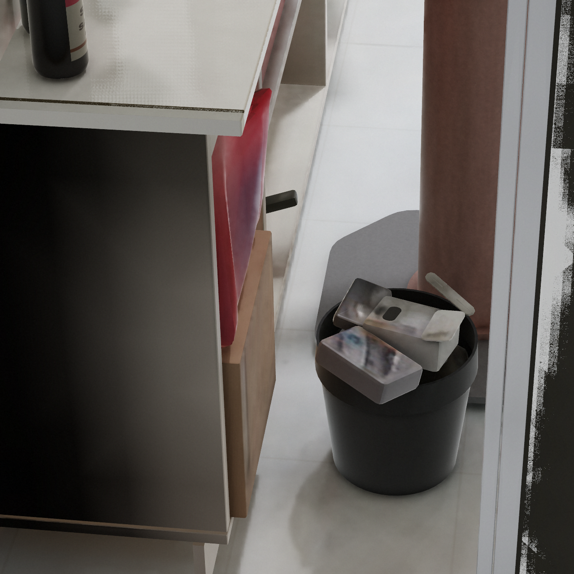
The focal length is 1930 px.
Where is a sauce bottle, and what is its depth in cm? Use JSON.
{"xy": [64, 35], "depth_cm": 215.1}
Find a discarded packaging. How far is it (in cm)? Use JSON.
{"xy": [349, 356], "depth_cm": 253.2}
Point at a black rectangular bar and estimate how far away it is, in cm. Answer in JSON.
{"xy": [272, 206], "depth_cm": 294.6}
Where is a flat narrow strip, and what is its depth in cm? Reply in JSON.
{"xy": [470, 309], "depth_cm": 265.8}
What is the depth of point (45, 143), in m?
2.186
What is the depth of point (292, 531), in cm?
267.9
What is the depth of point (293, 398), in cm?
290.8
